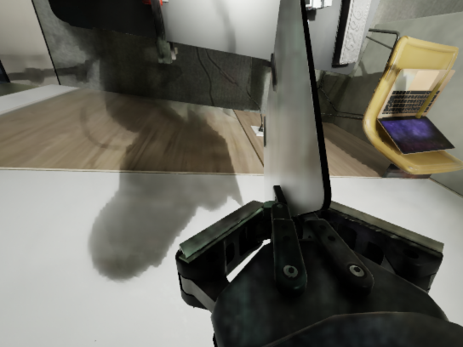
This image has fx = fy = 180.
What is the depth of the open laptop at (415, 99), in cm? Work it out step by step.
Actual size ≈ 34.2 cm
Opposite edges: (415, 69), (415, 152)
Size in the image = 152 - 69 = 83 px
Distance = focal length · actual size / size in the image = 180 · 34.2 / 83 = 74.2 cm
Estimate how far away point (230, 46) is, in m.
0.364
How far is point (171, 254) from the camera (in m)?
0.337
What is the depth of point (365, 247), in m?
0.109
